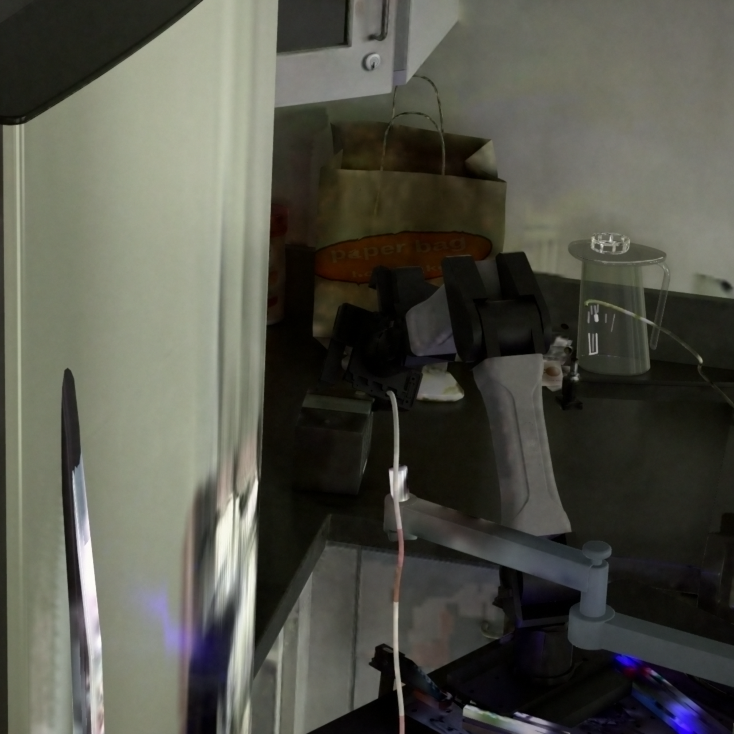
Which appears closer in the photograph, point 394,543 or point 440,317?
point 440,317

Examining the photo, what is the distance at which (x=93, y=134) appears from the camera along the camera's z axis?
58.52 inches

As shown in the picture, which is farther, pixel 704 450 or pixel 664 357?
pixel 664 357

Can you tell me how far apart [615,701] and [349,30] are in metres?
0.914

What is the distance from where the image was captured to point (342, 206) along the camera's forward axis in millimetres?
3252

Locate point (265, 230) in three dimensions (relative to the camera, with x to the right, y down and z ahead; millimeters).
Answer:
(-84, -112, 1987)

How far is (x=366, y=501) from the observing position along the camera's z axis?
299.3 cm

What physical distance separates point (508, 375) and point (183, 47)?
0.981 metres

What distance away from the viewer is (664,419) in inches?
128.59

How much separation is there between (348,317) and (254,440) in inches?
37.38

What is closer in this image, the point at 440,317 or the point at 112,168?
the point at 112,168

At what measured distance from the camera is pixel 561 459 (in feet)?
10.278

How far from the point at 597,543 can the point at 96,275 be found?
2.252ft

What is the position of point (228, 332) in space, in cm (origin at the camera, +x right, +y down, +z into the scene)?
(-10.7, -2.7, 186.8)

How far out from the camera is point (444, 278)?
2613 millimetres

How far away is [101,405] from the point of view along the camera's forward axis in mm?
1576

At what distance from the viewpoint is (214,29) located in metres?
1.702
